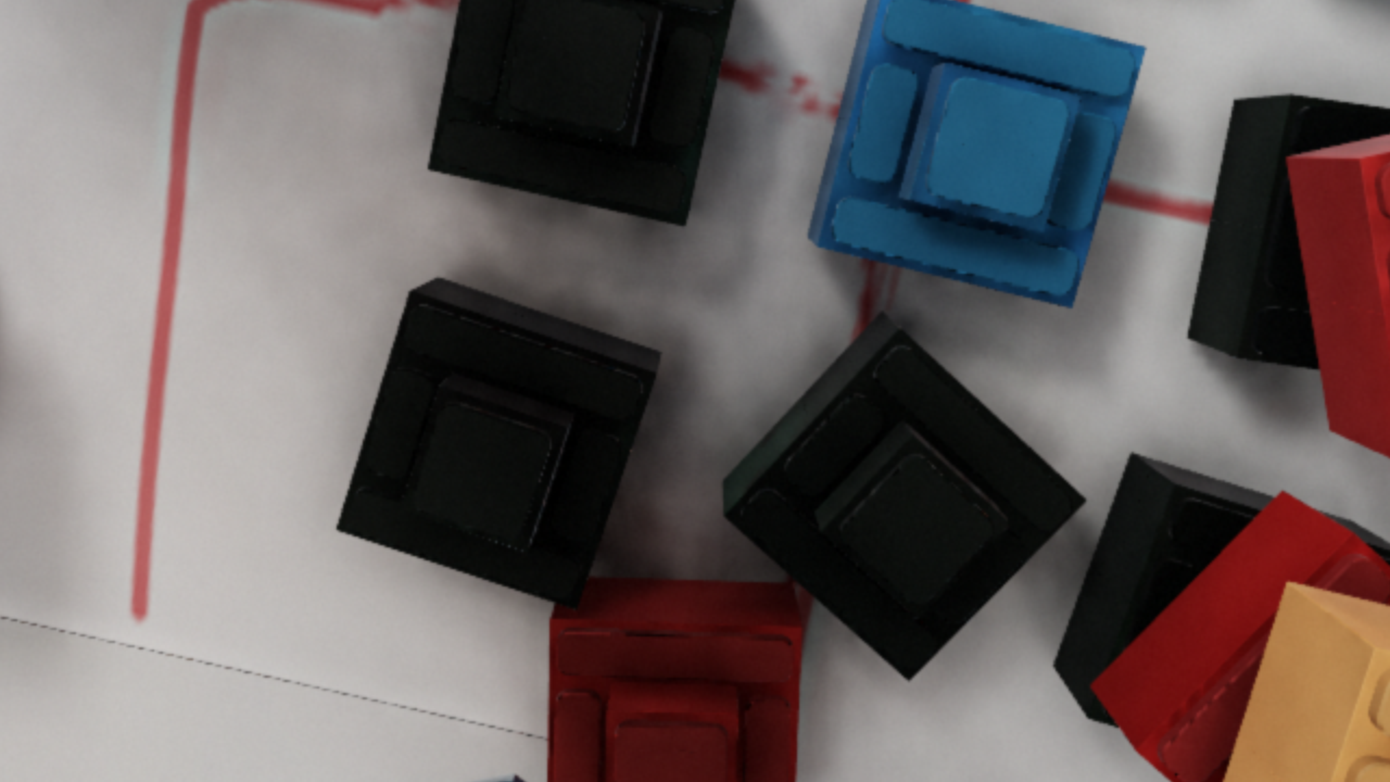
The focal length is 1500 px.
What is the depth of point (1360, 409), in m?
0.161
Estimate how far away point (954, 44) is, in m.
0.175
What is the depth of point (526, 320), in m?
0.190
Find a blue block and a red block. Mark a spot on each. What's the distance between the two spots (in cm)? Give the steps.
Blue block: pixel (976, 118), depth ≈ 16.7 cm
Red block: pixel (674, 665), depth ≈ 18.7 cm
Difference in the image plane ≈ 7.3 cm
Depth difference = 18.7 − 16.7 = 2.0 cm
Total distance = √(difference in the image plane² + depth difference²) = √(7.3² + 2.0²) = 7.6 cm
